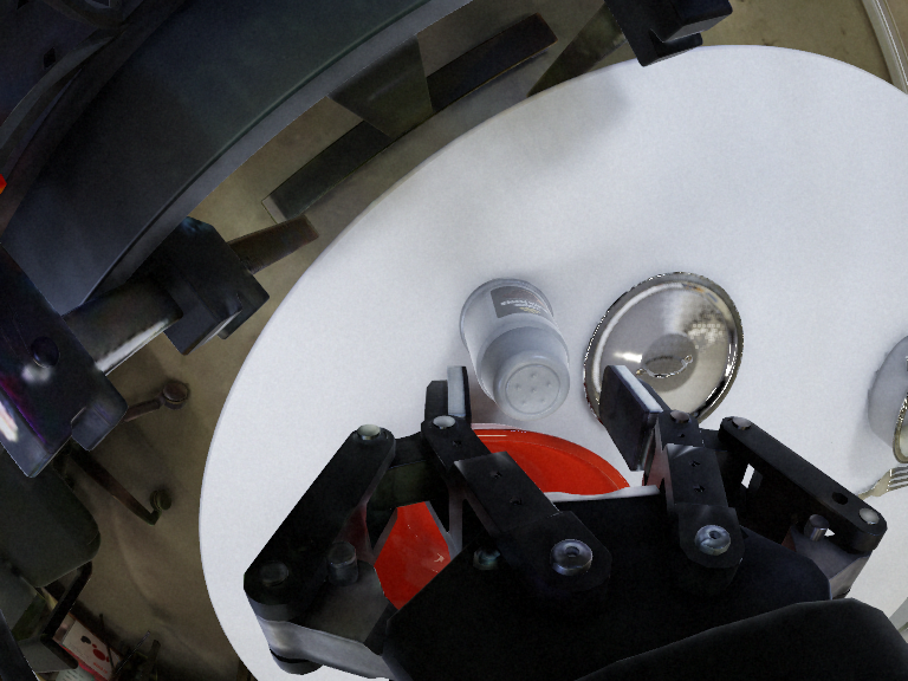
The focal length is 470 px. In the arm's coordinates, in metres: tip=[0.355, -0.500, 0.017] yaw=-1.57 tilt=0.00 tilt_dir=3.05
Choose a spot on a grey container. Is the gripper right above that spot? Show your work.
Grey container: pixel (507, 318)
Going straight down, the gripper lands at: (509, 328)
Gap right in the picture ≈ -0.008 m
Gap up in the picture ≈ 0.019 m
Picture right, in the arm's axes = (cos(yaw), sin(yaw)) = (cos(-1.57), sin(-1.57)) = (0.001, -1.000)
Picture up, in the arm's axes = (-sin(yaw), cos(yaw)) = (1.000, 0.001)
Move = gap right × picture right + gap up × picture up = -0.008 × (0.001, -1.000) + 0.019 × (1.000, 0.001) = (0.019, 0.008) m
Target = tip + move = (0.355, -0.500) + (0.019, 0.008) = (0.374, -0.492) m
Distance to move = √(0.019² + 0.008²) = 0.021 m
Lined up (within 0.02 m)? 0.021 ≥ 0.02, so no
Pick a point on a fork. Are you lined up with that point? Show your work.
Fork: pixel (883, 490)
Going straight down, the gripper lands at: (509, 328)
Gap right in the picture ≈ 0.367 m
Gap up in the picture ≈ -0.150 m
Picture right, in the arm's axes = (cos(yaw), sin(yaw)) = (cos(-1.57), sin(-1.57)) = (0.001, -1.000)
Picture up, in the arm's axes = (-sin(yaw), cos(yaw)) = (1.000, 0.001)
Move = gap right × picture right + gap up × picture up = 0.367 × (0.001, -1.000) + (-0.150) × (1.000, 0.001) = (-0.150, -0.367) m
Target = tip + move = (0.355, -0.500) + (-0.150, -0.367) = (0.205, -0.867) m
Distance to move = √((-0.150)² + (-0.367)²) = 0.396 m
Lined up (within 0.02 m)? 0.396 ≥ 0.02, so no
